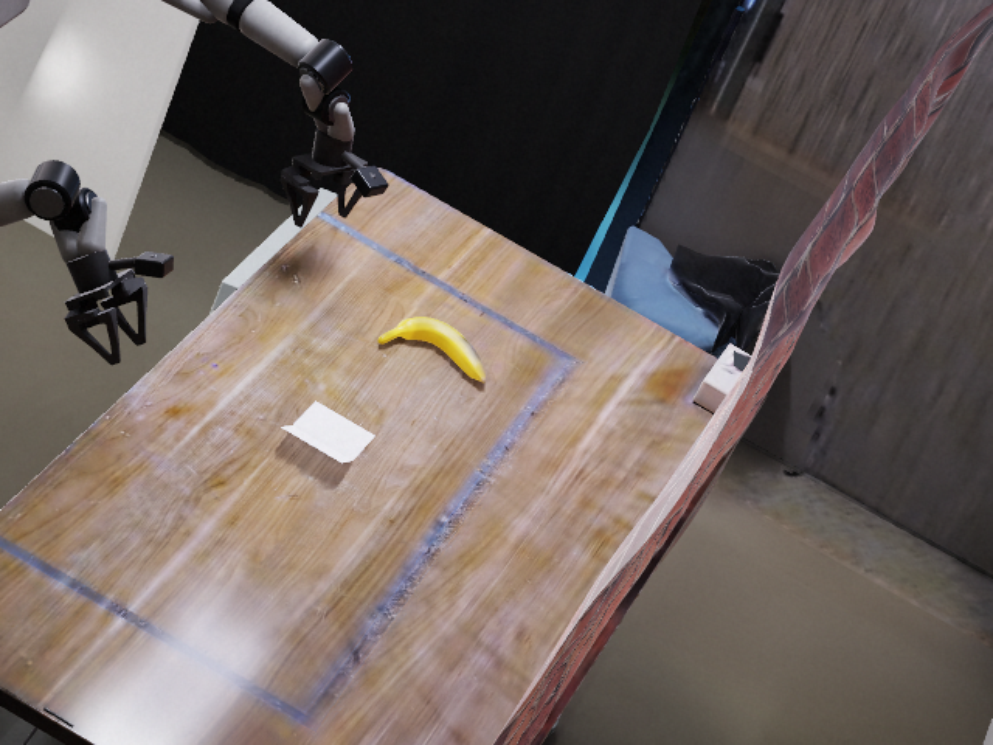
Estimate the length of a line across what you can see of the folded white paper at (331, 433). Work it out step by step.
Real size ≈ 10.0 cm
Endpoints: (301, 416), (361, 450)
Size in the image = √((361 - 301)² + (450 - 416)²) = 69 px
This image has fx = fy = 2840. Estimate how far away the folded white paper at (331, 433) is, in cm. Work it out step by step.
Distance from the camera = focal length · real size / size in the image = 2840 · 10.0 / 69 = 411.6 cm
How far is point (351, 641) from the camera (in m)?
3.739
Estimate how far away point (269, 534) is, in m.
3.848
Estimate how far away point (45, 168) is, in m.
3.748
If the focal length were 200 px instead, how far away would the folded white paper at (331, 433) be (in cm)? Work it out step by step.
Distance from the camera = focal length · real size / size in the image = 200 · 10.0 / 69 = 29.0 cm
